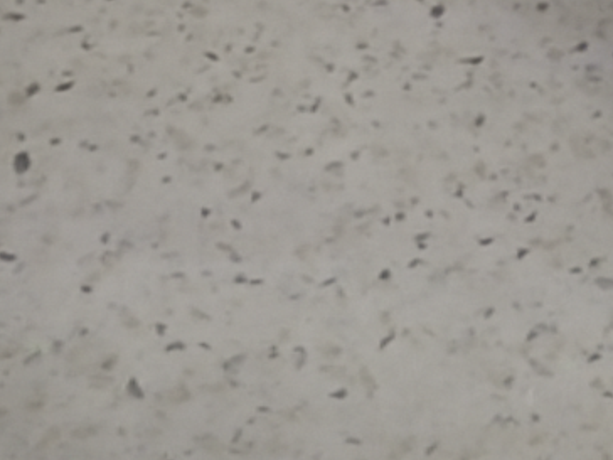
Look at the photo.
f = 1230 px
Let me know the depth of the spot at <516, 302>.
227 millimeters

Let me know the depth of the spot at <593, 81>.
259 millimeters

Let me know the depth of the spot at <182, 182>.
244 millimeters

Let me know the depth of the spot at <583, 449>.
209 millimeters

